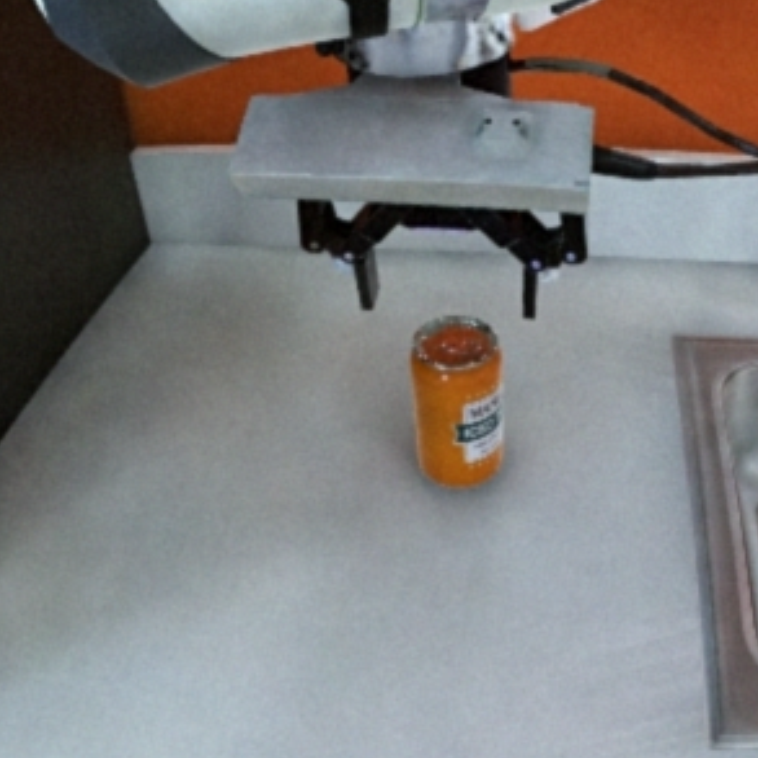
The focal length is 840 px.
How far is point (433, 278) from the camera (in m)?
0.765
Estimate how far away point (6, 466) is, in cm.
57.2
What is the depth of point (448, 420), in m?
0.509
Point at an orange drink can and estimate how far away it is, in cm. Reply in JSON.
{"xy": [461, 342], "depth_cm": 51.1}
